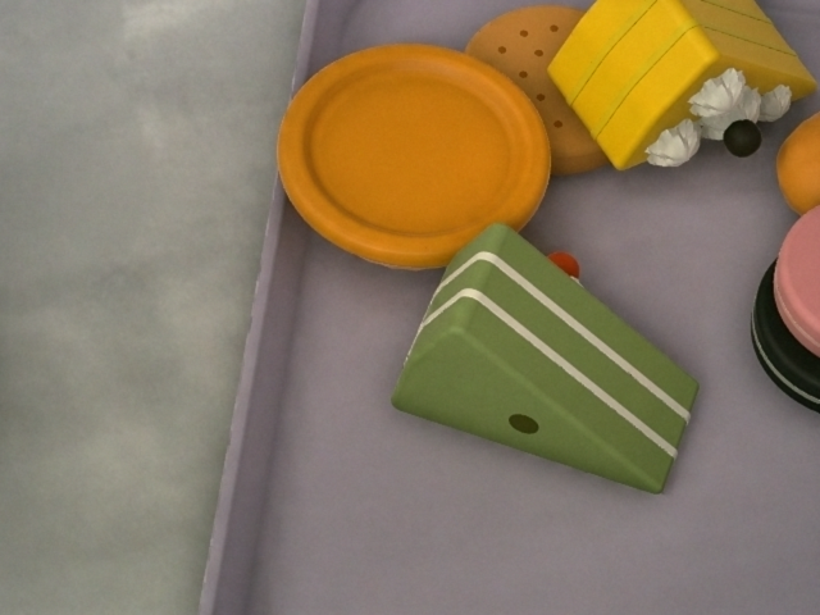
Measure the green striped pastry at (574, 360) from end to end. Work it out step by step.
True span: about 6.7 cm
Edge pixels: (428, 308), (694, 403)
Apparent span = sqrt((694 - 428)^2 + (403 - 308)^2) = 282 px
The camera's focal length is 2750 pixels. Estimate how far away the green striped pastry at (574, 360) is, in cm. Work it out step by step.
Distance from the camera = focal length * true span / apparent span = 2750 * 6.7 / 282 = 65.3 cm
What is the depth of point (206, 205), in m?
0.655
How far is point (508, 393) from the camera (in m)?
0.601
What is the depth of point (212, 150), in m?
0.664
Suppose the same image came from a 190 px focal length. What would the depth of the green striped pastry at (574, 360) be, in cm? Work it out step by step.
Distance from the camera = focal length * true span / apparent span = 190 * 6.7 / 282 = 4.5 cm
